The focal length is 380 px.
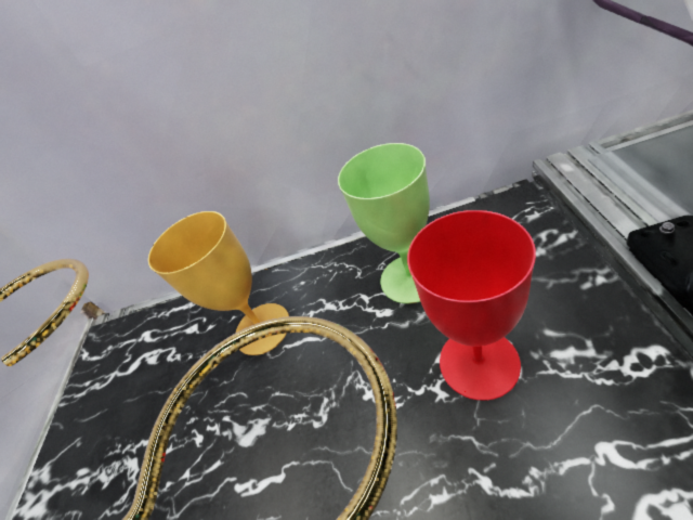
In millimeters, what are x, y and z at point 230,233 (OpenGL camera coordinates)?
(-115, 26, -374)

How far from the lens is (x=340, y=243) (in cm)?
57.3

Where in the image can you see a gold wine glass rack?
(151,482)

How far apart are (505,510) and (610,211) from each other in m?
0.356

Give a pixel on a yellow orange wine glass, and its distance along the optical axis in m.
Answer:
[175, 256], 0.408 m

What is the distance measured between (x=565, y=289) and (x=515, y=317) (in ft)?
0.594

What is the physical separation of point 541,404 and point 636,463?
0.072m

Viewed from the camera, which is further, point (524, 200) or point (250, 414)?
point (524, 200)

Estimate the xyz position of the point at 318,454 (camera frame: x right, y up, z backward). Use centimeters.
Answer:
(-2.7, -18.7, -36.5)

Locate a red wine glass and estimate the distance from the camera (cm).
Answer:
(475, 297), 33.4 cm

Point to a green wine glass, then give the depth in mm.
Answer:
[378,206], 335 mm

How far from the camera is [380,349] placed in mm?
420

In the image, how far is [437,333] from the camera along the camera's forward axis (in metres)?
0.412

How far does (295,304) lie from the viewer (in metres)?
0.500

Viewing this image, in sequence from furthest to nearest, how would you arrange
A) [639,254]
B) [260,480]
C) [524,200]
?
[524,200] → [639,254] → [260,480]

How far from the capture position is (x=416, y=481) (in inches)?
12.84

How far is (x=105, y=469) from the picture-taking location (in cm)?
42.2

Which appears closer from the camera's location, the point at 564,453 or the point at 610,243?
the point at 564,453

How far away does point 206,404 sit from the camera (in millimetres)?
439

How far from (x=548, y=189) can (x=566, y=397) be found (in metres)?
0.297

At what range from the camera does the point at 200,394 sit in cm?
45.0
